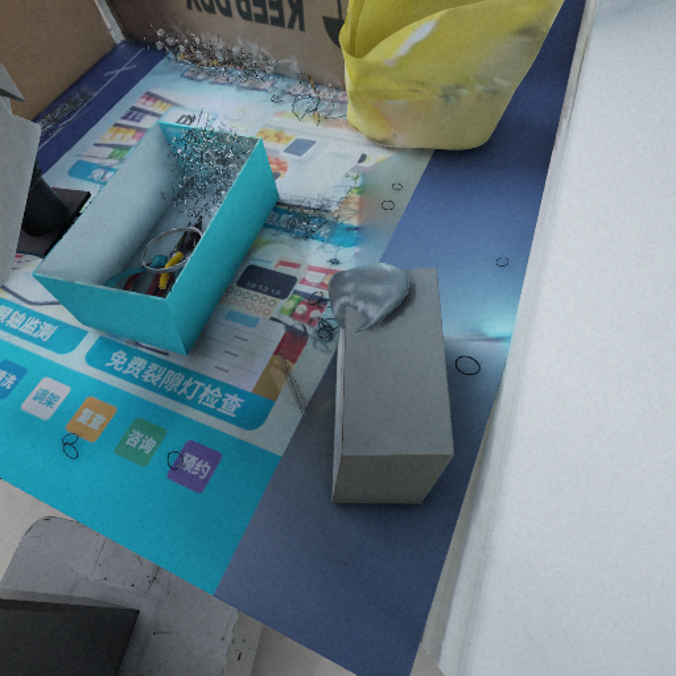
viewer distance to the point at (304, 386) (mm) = 532
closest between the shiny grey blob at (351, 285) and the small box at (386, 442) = small box
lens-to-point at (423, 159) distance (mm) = 700
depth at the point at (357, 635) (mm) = 404
